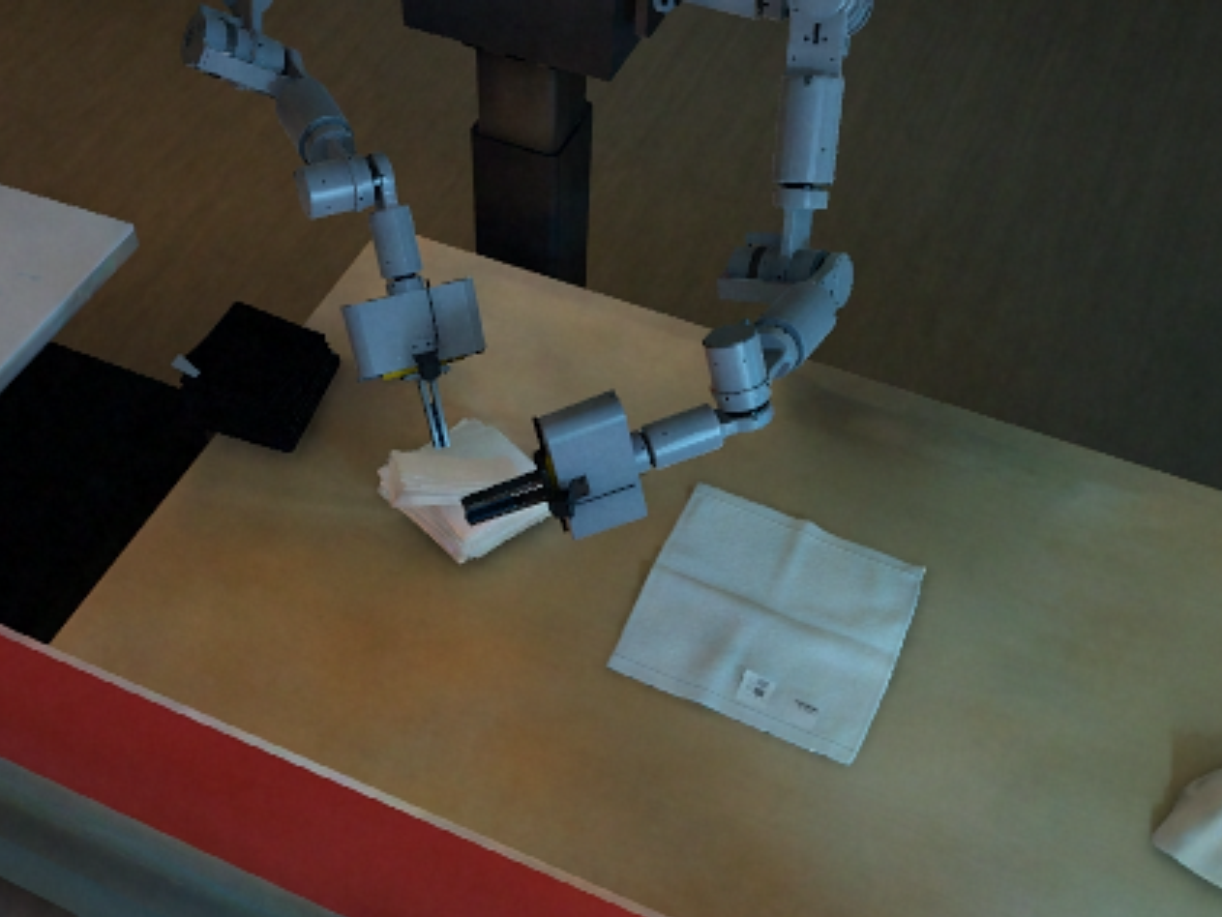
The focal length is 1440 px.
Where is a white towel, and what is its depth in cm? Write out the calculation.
Location: (834, 616)
Edges: (650, 571), (893, 670)
Size in pixels = √((893 - 650)² + (670 - 571)²) = 262 px
Actual size ≈ 30.7 cm
Depth = focal length · actual size / size in pixels = 1440 · 30.7 / 262 = 168.7 cm
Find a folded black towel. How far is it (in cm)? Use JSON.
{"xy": [251, 352], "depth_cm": 183.9}
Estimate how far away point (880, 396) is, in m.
1.92
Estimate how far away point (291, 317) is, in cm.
307.7
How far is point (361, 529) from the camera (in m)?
1.80
